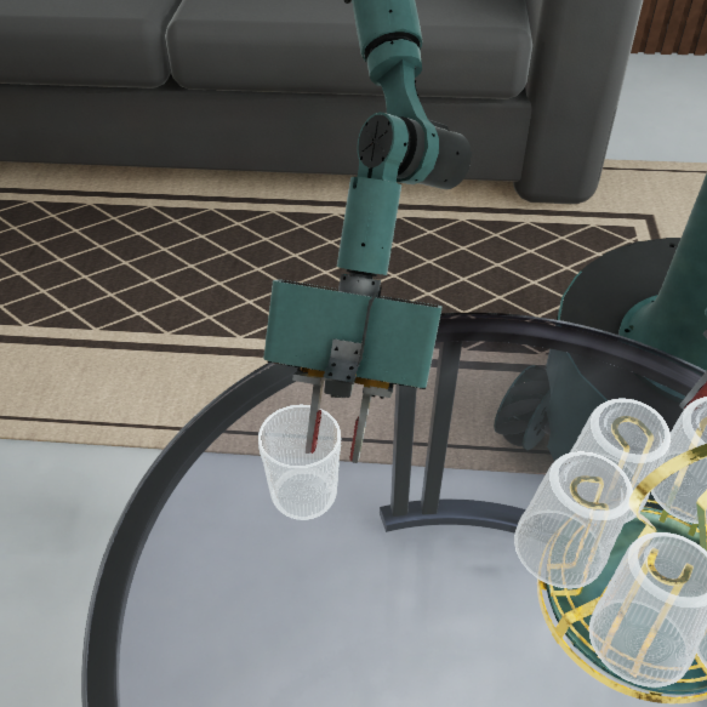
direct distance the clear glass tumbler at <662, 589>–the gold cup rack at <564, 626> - 0.16 metres
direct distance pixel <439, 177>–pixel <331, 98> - 1.15 metres
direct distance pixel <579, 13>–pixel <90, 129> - 1.11 metres
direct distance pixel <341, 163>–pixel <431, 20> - 0.38 metres
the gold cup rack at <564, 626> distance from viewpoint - 0.72 metres
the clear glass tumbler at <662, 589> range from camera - 0.58 metres
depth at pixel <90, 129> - 1.94 metres
